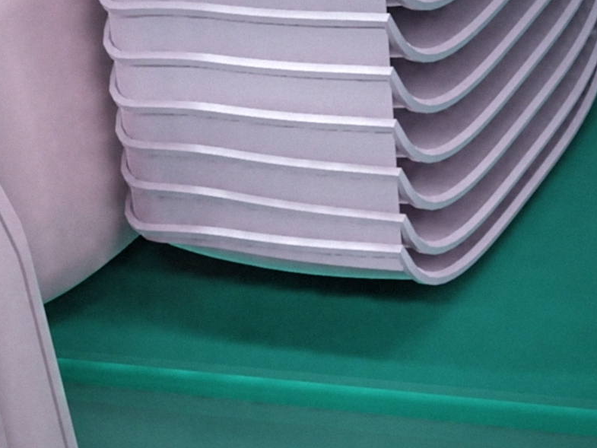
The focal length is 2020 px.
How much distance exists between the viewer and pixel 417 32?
37.5 cm

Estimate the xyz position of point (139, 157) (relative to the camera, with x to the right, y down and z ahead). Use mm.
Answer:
(-30, -13, 384)

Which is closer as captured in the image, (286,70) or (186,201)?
(286,70)

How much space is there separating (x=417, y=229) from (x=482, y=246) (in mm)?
13

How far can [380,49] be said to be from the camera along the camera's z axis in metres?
0.343

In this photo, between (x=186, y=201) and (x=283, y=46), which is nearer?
(x=283, y=46)

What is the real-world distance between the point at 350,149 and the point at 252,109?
2.0 cm

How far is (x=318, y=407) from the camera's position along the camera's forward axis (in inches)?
14.68

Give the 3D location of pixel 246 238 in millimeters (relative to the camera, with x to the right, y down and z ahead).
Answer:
(-10, 3, 373)

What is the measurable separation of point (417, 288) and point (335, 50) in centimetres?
6.2

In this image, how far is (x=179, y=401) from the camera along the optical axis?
38.4cm

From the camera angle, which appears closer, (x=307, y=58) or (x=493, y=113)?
(x=307, y=58)

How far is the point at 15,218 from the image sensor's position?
311 millimetres

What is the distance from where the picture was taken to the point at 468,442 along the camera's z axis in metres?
0.355

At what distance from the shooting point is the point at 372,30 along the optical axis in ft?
1.123

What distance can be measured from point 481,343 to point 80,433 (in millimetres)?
78

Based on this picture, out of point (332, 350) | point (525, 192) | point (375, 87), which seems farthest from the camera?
point (525, 192)

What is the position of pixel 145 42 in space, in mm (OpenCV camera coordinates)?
(-28, -33, 369)

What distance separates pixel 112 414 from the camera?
385mm

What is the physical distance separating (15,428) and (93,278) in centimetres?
11.2

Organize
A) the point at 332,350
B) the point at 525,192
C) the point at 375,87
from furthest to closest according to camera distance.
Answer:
the point at 525,192, the point at 332,350, the point at 375,87

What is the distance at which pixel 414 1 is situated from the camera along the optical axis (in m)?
0.345

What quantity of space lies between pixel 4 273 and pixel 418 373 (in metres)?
0.093
